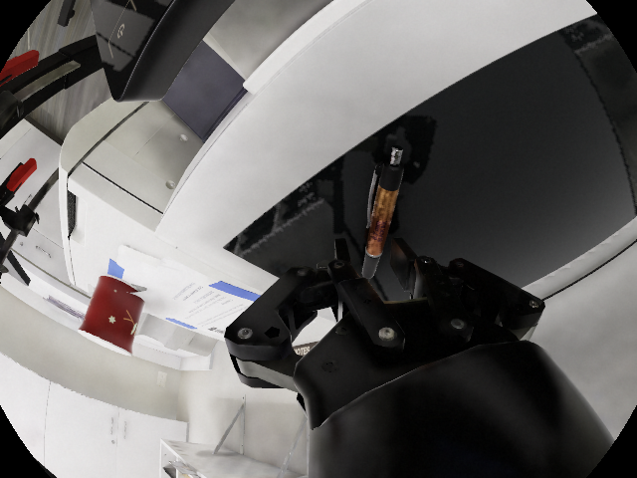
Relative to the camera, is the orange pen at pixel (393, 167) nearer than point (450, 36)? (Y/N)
N
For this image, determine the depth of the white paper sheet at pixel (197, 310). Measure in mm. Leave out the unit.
331
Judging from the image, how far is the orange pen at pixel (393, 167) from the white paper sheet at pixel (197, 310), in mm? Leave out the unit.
339
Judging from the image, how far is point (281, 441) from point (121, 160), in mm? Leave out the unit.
948
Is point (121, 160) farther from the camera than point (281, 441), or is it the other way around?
point (281, 441)
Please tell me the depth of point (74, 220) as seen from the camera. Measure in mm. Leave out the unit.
197
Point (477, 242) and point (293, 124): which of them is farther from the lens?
point (477, 242)
